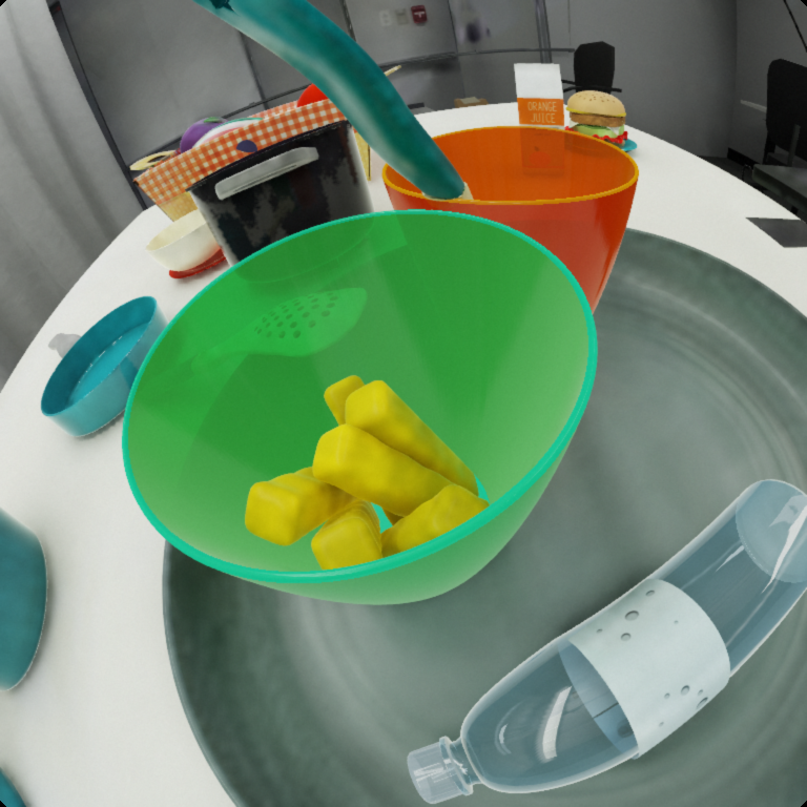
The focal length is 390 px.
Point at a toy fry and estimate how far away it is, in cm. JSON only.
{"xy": [343, 451], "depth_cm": 7.4}
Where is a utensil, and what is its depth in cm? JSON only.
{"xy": [262, 19], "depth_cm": 3.0}
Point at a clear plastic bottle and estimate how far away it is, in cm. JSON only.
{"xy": [580, 727], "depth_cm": 4.8}
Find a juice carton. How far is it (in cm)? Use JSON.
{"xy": [543, 100], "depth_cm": 24.2}
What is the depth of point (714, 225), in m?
0.21
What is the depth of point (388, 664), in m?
0.09
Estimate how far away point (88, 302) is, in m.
0.36
